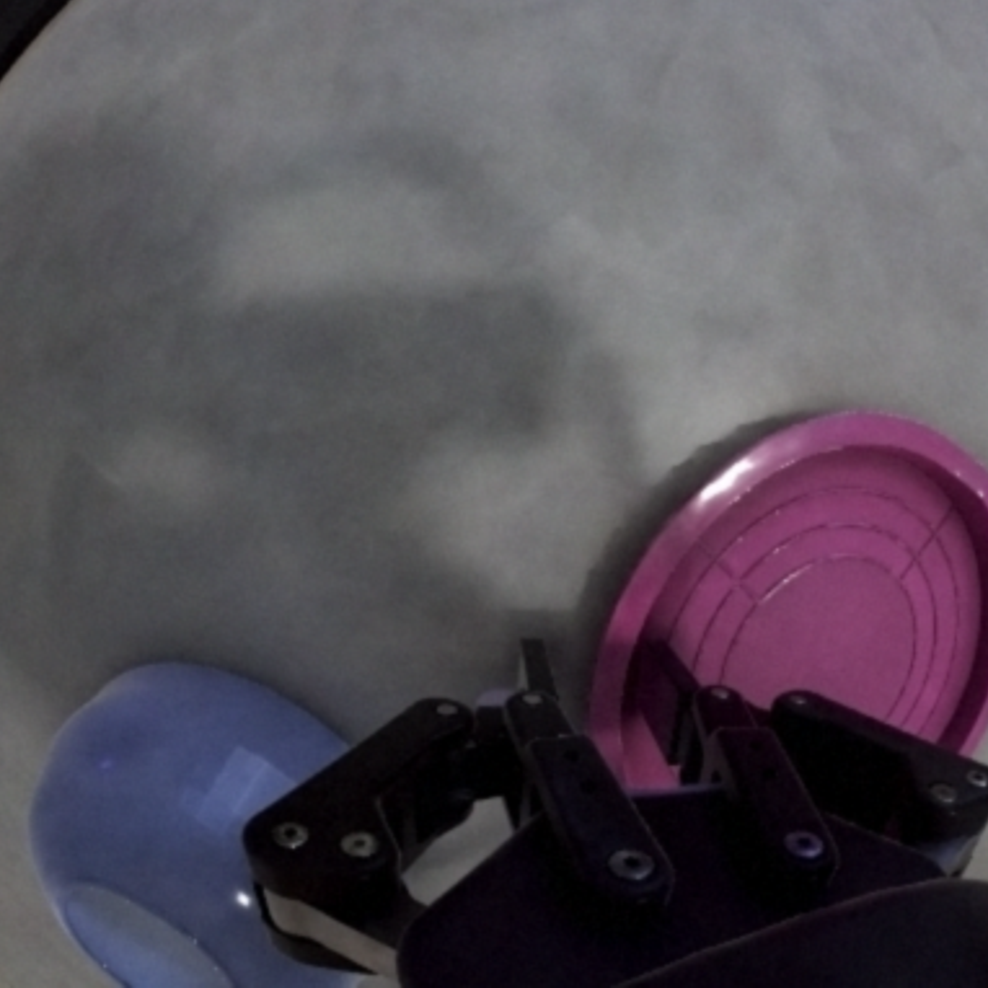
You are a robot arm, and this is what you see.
Fingertips to the surface at (365, 528), what's the distance? Use inches. Use a full sentence. Right now, the surface at (365, 528) is 3.2 in from the gripper tips.
Based on the hand-eye camera, up or down to aim at the surface at (267, 559)? Use a full sentence. In image space, the end effector points at the surface at (267, 559) after moving up.
How would the gripper need to translate, in its own coordinates, for its tips to touch the surface at (236, 562)? Use inches. Use a full sentence. From the current fingertip position, the surface at (236, 562) is reached by moving 4.5 in left, 1.1 in up and 0.4 in forward.
Should the hand be moved left or right to match up with the surface at (267, 559)? Use a full sentence. To center on the surface at (267, 559), the arm must translate left.
Depth to the surface at (267, 559), please. Use inches. Use a full sentence. The camera sees the surface at (267, 559) at a depth of 6.7 in.
